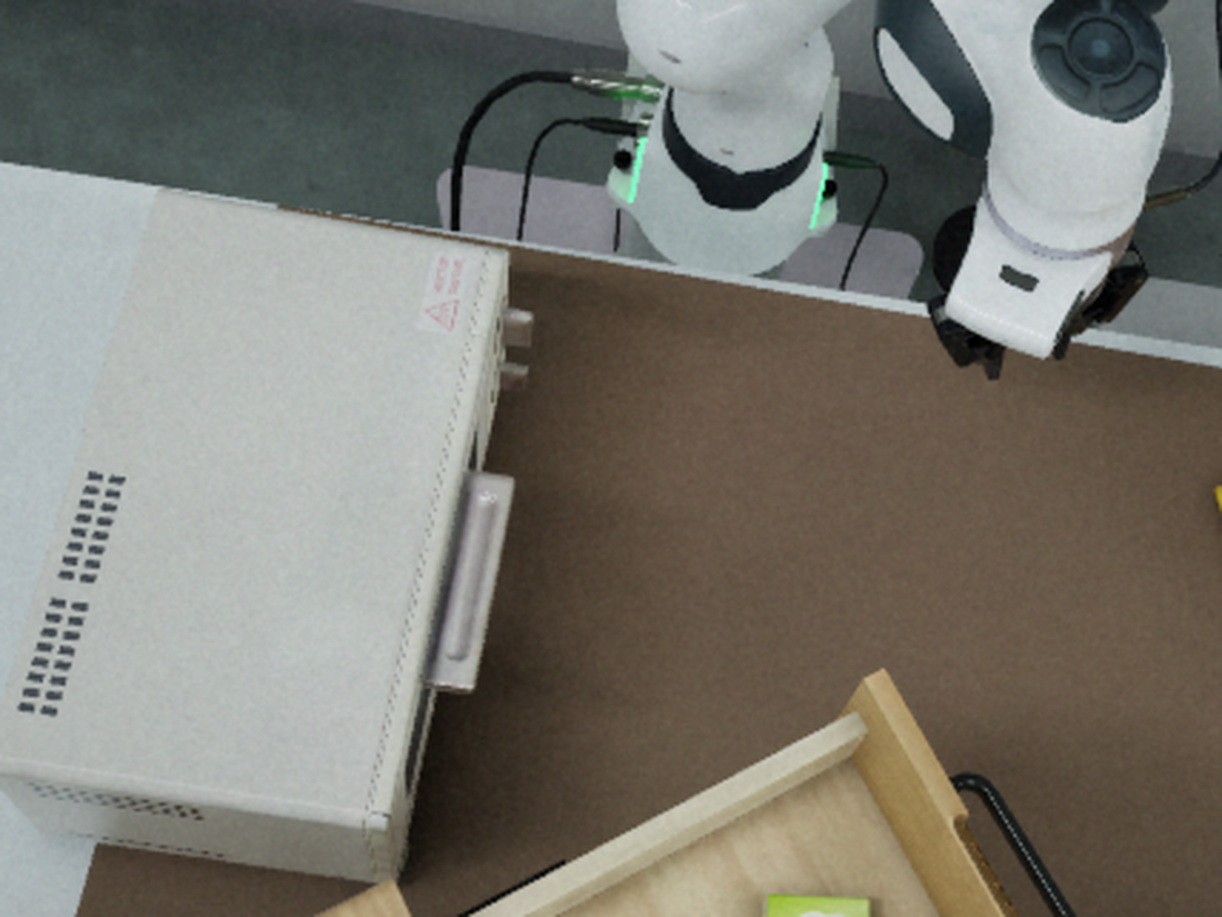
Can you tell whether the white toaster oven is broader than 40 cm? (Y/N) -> N
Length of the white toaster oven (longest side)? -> 38.6 cm
